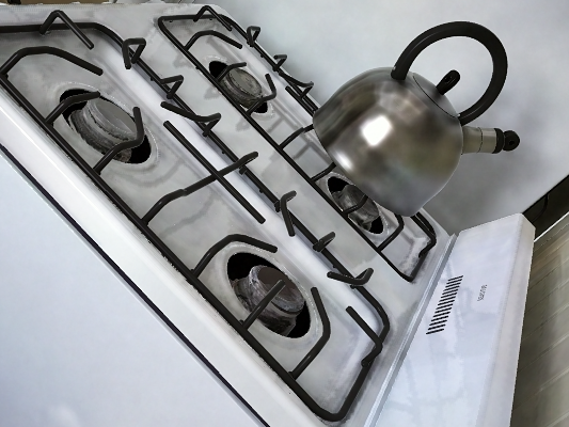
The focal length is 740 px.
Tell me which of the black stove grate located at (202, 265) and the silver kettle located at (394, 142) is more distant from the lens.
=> the silver kettle
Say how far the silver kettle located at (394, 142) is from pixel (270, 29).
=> approximately 43.1 cm
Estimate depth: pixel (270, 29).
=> approximately 122.4 cm
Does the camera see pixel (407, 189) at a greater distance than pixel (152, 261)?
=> yes
